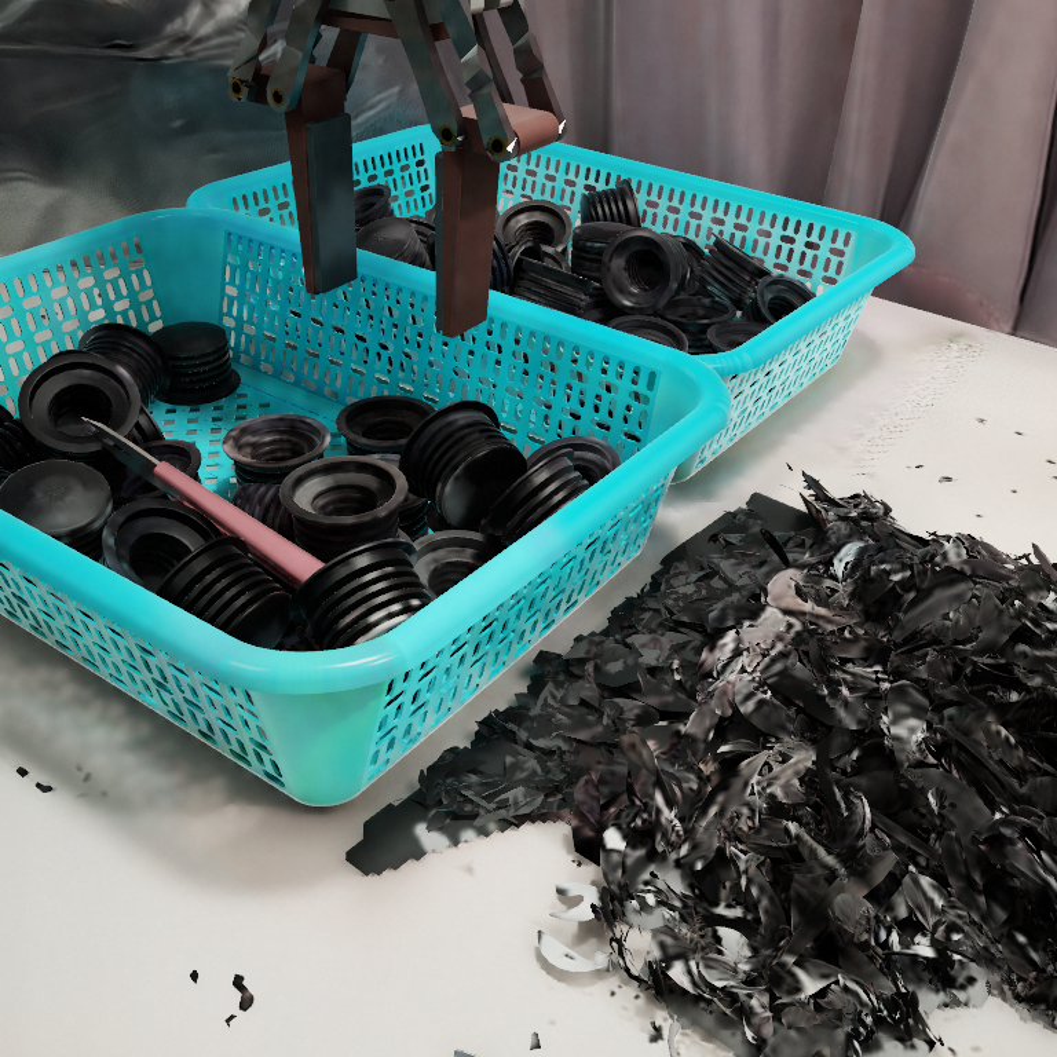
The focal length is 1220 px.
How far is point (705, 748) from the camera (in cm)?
34.2
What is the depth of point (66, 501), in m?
0.35
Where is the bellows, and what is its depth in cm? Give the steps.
Location: (732, 275)
Edges: (714, 295), (743, 251)
Apparent size = √((743 - 714)² + (295 - 251)²) = 53 px
Actual size ≈ 2.4 cm
Depth = focal length · actual size / apparent size = 1220 · 2.4 / 53 = 55.2 cm
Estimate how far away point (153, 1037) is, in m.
0.27
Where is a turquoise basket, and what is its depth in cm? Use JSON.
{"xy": [860, 274], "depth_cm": 50.4}
